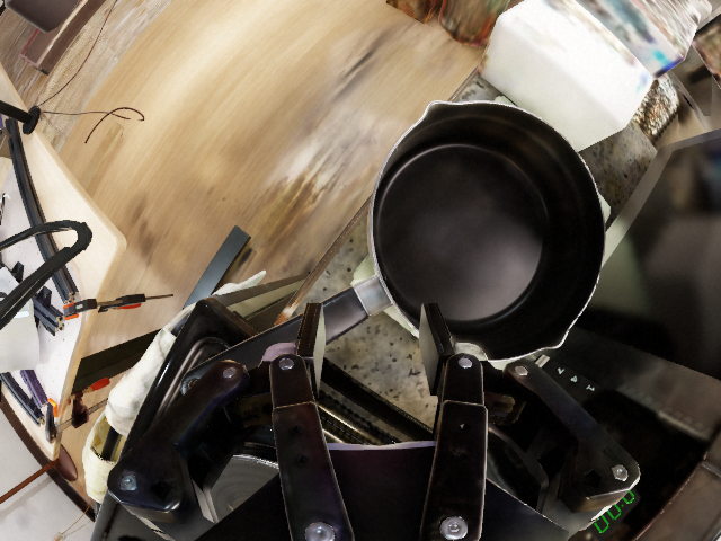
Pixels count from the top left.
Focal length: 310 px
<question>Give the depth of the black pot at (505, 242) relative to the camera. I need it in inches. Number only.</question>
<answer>11.9</answer>
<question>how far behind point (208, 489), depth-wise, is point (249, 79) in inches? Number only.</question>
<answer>41.8</answer>
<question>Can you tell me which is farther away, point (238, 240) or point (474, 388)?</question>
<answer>point (238, 240)</answer>
